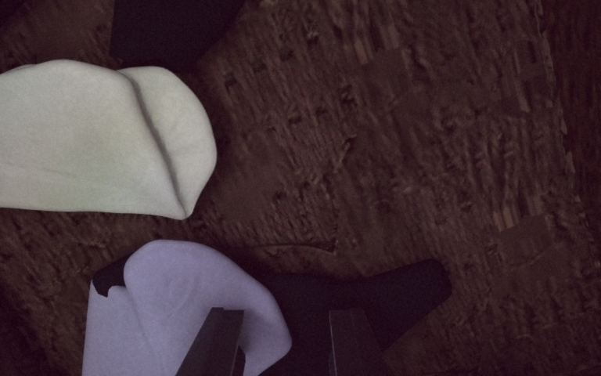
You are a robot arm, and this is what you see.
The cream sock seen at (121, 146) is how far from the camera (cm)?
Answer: approx. 17.5 cm
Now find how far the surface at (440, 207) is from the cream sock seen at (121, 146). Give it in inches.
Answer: approx. 4.9 in
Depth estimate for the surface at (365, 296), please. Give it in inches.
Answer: approx. 8.1 in
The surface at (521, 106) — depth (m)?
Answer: approx. 0.194 m
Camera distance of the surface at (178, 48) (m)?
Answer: approx. 0.171 m
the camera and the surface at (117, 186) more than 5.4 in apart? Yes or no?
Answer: yes
